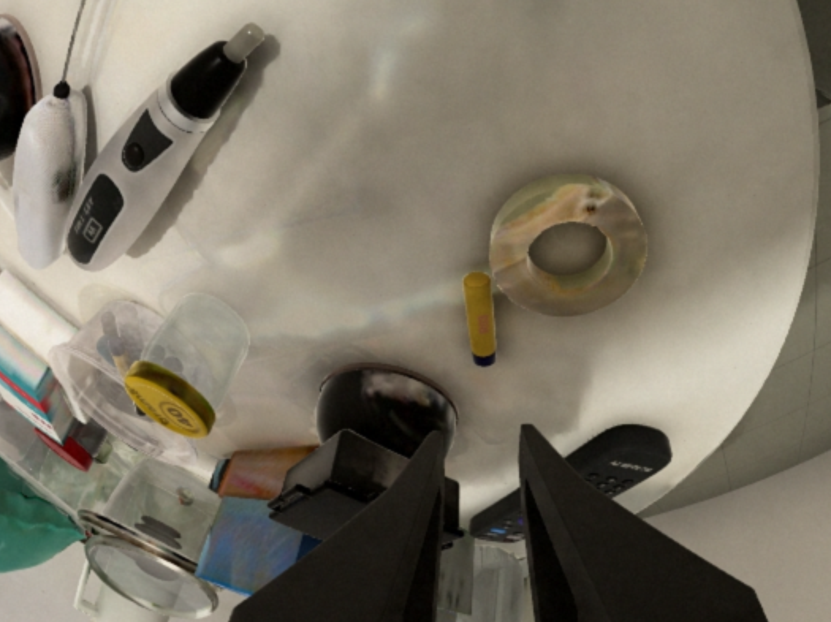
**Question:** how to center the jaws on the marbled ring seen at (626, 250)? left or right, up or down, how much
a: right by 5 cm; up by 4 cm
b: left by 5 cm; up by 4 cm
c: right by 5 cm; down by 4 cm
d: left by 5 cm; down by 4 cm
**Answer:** a

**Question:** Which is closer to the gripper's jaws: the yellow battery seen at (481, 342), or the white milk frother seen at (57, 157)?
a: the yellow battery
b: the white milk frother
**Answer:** a

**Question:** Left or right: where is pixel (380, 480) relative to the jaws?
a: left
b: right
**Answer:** a

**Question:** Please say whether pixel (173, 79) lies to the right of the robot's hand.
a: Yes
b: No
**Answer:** b

